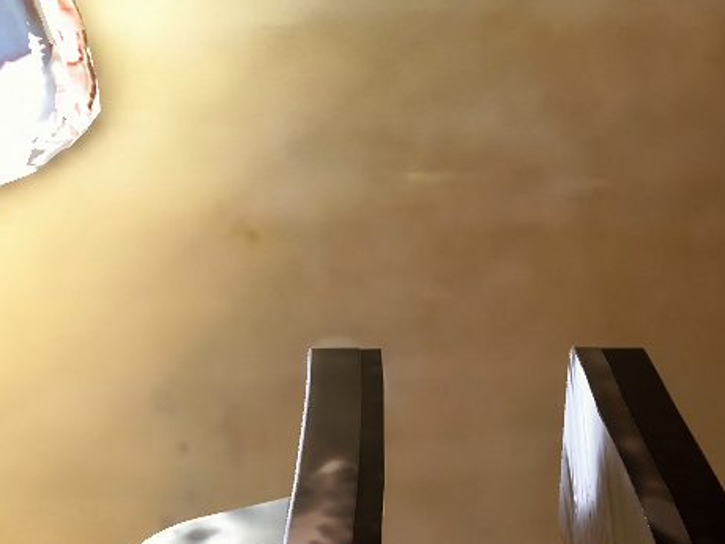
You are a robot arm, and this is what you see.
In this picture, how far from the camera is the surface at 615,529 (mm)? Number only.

95

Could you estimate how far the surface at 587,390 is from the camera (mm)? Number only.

106

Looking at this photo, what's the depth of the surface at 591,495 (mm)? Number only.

104

